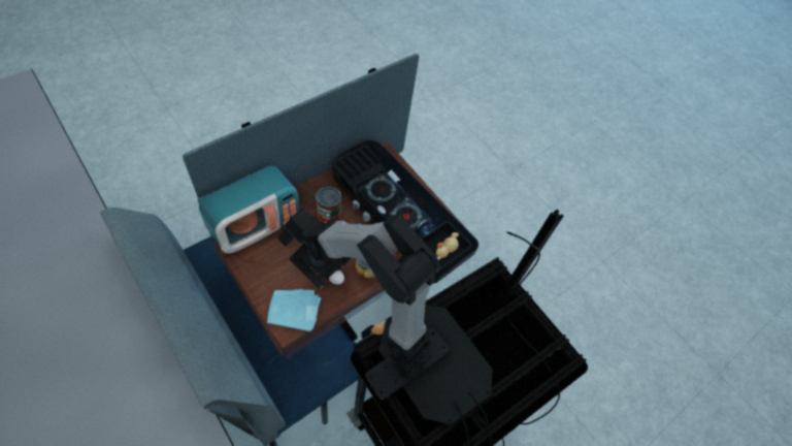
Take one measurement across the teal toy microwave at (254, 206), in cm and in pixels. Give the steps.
True size ≈ 23.7 cm
Opposite edges: (207, 229), (294, 188)
Size in pixels = √((294 - 207)² + (229 - 188)²) = 96 px
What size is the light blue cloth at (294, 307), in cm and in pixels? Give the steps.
True size ≈ 11.9 cm
Opposite edges: (270, 302), (317, 312)
Size in pixels = √((317 - 270)² + (312 - 302)²) = 48 px
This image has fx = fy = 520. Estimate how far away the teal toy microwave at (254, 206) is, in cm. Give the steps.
Depth = focal length × true size / size in pixels = 520 × 23.7 / 96 = 128.4 cm
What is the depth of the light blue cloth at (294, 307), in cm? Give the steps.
Depth = focal length × true size / size in pixels = 520 × 11.9 / 48 = 128.9 cm
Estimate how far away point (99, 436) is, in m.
1.047
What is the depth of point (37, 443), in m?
1.029
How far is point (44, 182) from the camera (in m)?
1.359
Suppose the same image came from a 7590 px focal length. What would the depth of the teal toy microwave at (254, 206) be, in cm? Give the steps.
Depth = focal length × true size / size in pixels = 7590 × 23.7 / 96 = 1873.8 cm
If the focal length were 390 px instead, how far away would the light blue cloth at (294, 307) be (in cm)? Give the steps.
Depth = focal length × true size / size in pixels = 390 × 11.9 / 48 = 96.7 cm
